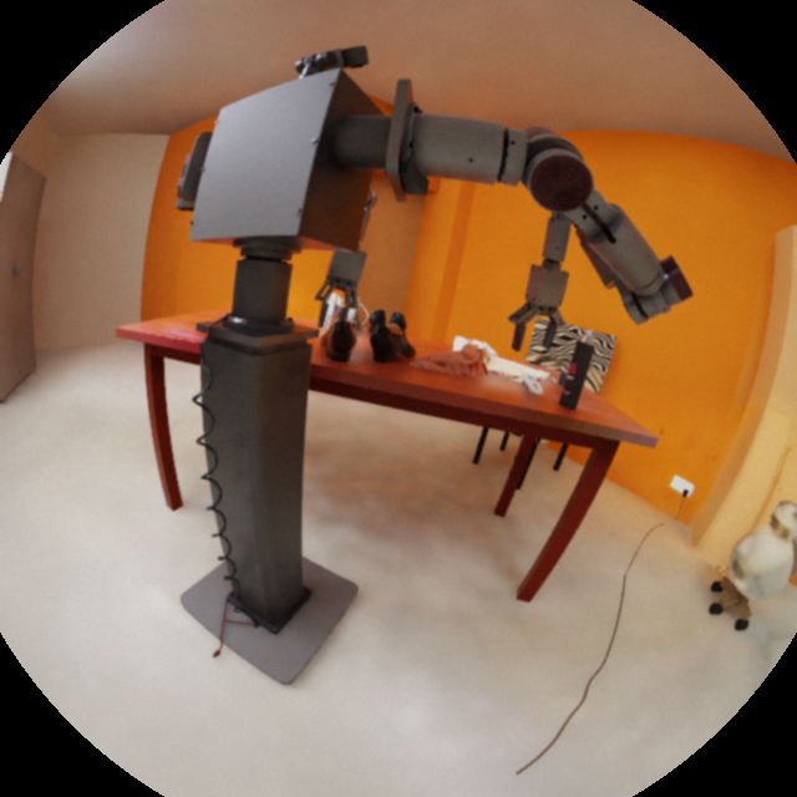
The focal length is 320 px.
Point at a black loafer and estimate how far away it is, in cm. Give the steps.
Position in the image: (344, 341)
Edges: (328, 357), (351, 323)
Size in pixels = sqrt((351 - 328)^2 + (357 - 323)^2) = 41 px
True size ≈ 9.6 cm
Distance = focal length * true size / size in pixels = 320 * 9.6 / 41 = 74.9 cm
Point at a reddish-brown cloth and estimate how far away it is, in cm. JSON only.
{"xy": [468, 358], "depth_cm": 85.4}
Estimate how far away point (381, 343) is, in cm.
77.3
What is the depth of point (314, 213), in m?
0.370
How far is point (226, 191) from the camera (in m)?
0.384
